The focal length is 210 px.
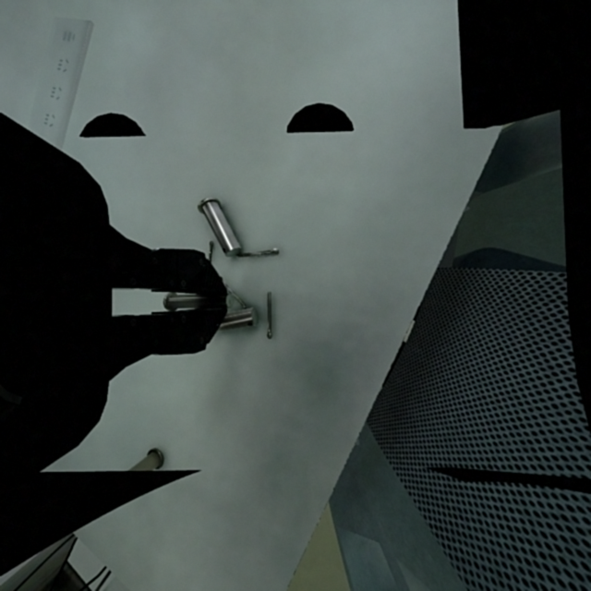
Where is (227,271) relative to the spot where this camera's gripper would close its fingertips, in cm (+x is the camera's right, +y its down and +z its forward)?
(-0.4, -3.5, 5.7)

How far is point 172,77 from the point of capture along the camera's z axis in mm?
282

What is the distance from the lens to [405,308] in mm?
207

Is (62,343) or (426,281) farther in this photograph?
(426,281)

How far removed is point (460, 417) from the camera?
0.187 m

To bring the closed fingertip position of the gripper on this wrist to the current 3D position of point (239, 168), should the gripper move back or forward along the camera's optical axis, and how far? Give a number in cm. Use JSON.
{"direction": "forward", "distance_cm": 5.3}

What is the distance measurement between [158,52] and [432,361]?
0.522m

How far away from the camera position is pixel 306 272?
0.767 feet

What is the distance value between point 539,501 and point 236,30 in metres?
0.510

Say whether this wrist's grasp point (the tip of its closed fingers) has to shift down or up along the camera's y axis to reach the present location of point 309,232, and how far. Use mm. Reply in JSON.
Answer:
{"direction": "up", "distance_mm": 74}

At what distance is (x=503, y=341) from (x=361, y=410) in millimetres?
137

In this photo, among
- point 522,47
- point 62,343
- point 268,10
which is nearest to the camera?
point 522,47

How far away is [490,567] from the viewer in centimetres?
13.7

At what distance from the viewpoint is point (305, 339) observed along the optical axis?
0.768 ft

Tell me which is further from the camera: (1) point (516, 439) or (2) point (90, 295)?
(1) point (516, 439)

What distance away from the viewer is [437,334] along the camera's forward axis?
0.781 feet

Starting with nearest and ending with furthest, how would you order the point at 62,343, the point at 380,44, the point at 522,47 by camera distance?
the point at 522,47 → the point at 62,343 → the point at 380,44

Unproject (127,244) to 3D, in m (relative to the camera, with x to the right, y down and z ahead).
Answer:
(-0.076, -0.023, 0.098)

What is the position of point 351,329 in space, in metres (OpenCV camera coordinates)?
(0.058, 0.035, 0.221)

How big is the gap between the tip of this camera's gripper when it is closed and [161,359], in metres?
0.155

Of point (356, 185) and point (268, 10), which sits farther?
point (268, 10)

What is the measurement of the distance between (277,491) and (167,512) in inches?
6.64

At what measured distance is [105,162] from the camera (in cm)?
31.4

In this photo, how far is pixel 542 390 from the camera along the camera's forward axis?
0.146 m

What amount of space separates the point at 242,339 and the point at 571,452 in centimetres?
26.3

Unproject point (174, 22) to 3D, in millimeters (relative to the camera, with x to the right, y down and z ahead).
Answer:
(-159, -357, 281)

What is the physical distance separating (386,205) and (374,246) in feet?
0.134
